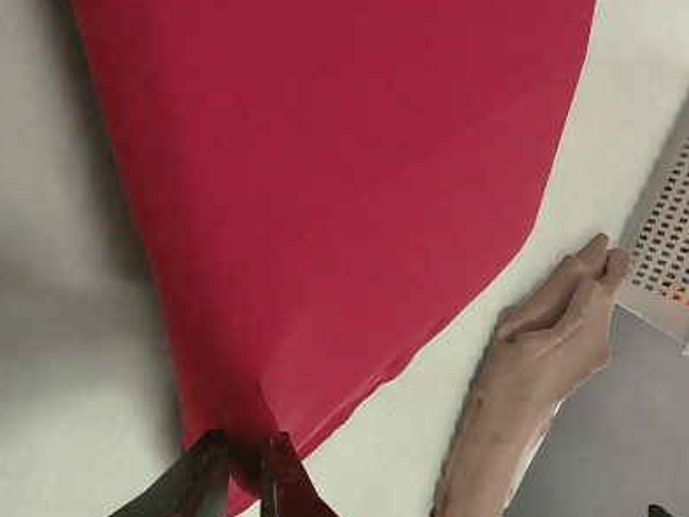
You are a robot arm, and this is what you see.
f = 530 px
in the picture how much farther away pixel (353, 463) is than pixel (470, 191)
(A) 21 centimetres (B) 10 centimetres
B
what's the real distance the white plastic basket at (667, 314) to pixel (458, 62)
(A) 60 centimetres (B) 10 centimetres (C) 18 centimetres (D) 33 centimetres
A
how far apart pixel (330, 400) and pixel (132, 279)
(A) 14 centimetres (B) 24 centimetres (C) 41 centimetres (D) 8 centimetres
D
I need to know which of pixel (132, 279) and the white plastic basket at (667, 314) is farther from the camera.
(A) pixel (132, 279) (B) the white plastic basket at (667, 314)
B
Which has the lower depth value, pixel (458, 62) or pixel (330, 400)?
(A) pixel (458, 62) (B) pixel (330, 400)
A
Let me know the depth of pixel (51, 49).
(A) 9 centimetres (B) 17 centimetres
A
